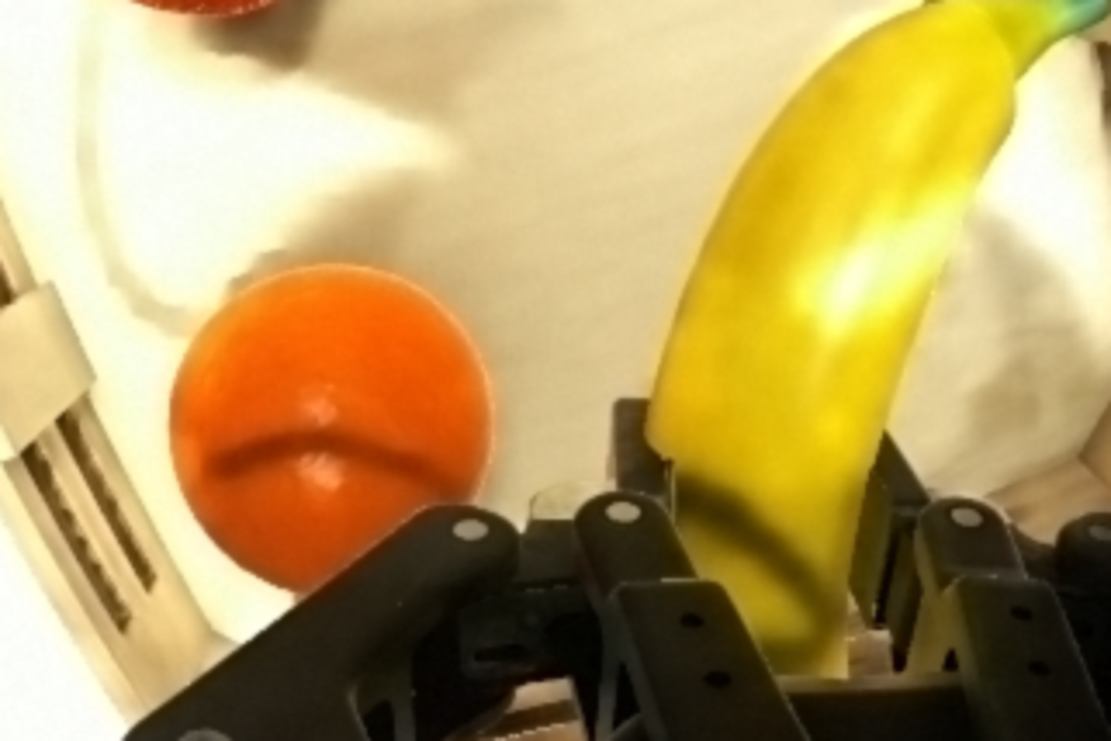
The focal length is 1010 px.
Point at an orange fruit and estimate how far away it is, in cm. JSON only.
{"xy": [333, 351], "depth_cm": 18.8}
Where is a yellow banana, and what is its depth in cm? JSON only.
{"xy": [929, 112], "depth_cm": 12.7}
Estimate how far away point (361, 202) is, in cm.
24.0
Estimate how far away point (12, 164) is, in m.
0.237
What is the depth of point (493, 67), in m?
0.232
